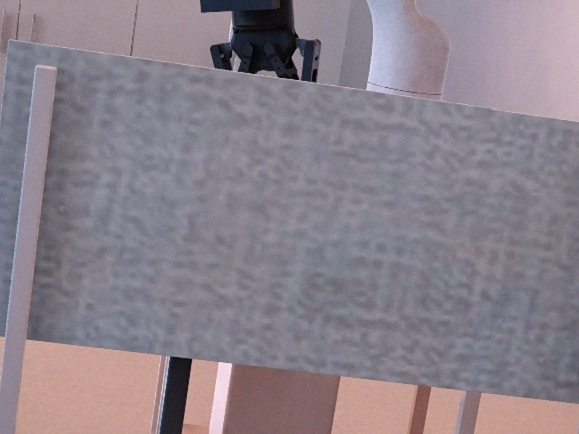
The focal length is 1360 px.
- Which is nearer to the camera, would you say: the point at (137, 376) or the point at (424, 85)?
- the point at (424, 85)
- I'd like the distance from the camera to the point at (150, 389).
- 3.13m
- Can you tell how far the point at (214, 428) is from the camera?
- 2.30m
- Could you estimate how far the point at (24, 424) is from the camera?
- 2.81m
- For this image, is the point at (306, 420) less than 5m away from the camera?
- yep
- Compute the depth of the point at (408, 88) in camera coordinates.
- 1.91m
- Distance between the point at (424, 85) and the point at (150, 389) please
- 1.44m
